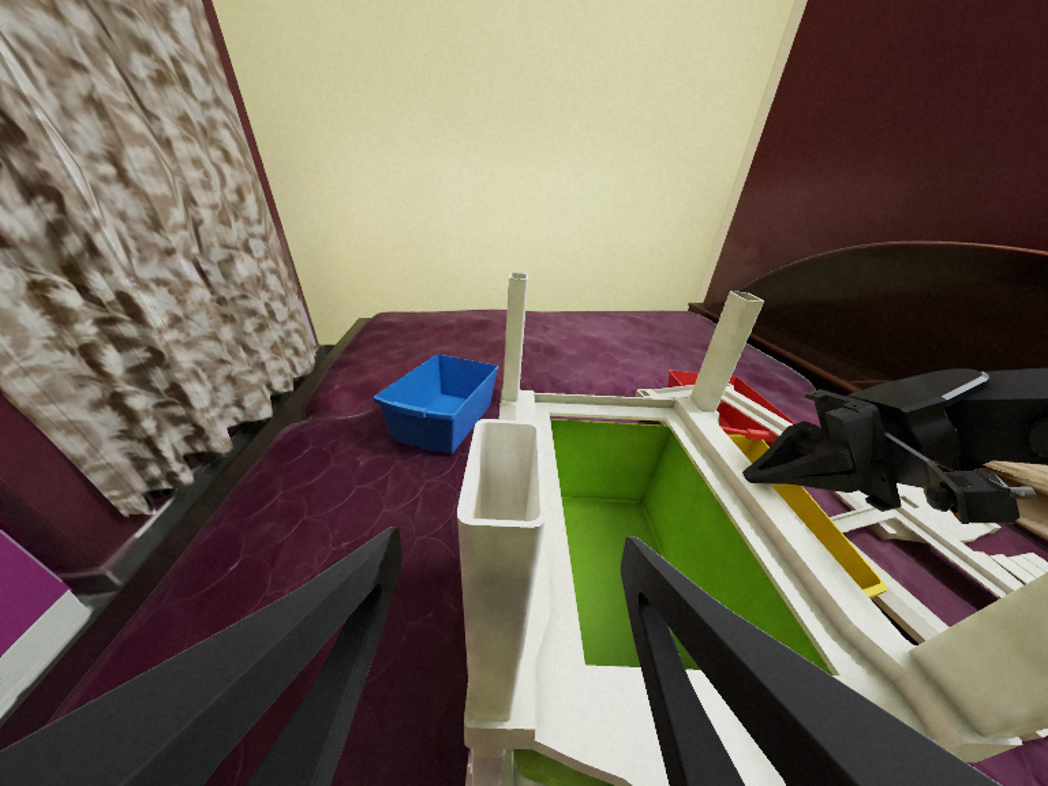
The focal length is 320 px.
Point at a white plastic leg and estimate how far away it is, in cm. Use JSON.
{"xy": [511, 550], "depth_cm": 7.6}
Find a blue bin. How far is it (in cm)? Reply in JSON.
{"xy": [448, 415], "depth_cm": 79.5}
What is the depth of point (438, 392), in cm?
116.1
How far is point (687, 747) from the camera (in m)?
0.068
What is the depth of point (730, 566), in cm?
33.3
